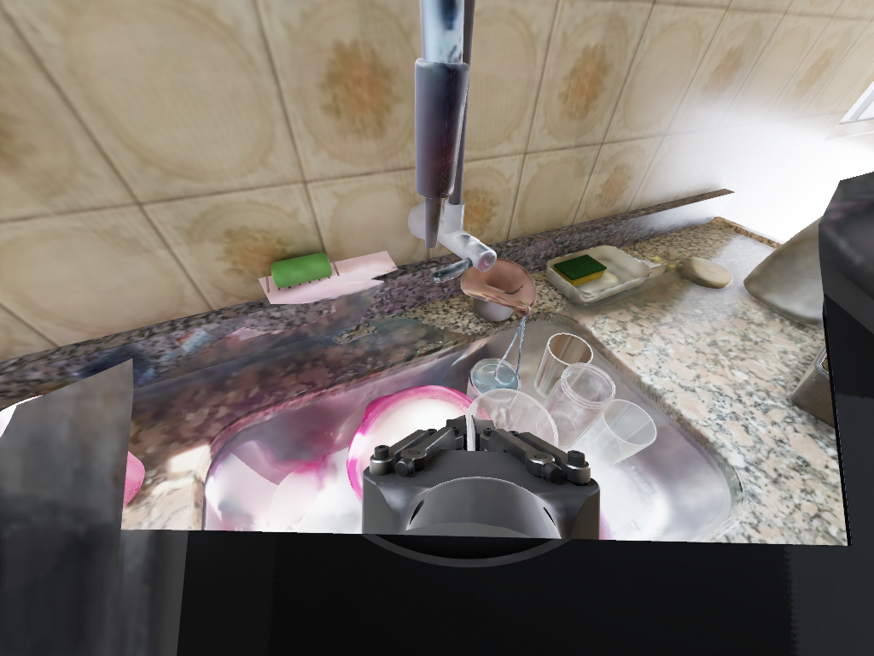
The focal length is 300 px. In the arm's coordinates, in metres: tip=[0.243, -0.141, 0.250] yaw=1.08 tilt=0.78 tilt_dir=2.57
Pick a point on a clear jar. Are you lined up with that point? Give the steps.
Clear jar: at (582, 404)
Spot straight below the gripper: (453, 491)
Error right in the picture ≈ 0.157 m
Error up in the picture ≈ 0.087 m
Picture right, in the arm's axes = (cos(yaw), sin(yaw)) = (cos(1.08), sin(1.08)) = (0.471, 0.882)
Picture up, in the arm's axes = (-sin(yaw), cos(yaw)) = (-0.882, 0.471)
Move = error right · picture right + error up · picture up = 0.157 · (0.471, 0.882) + 0.087 · (-0.882, 0.471) = (-0.003, 0.179) m
Goal = tip + move = (0.243, -0.141) + (-0.003, 0.179) = (0.240, 0.038) m
Distance to move = √((-0.003)² + 0.179²) = 0.179 m
Lined up (within 0.02 m)? 0.179 ≥ 0.02, so no
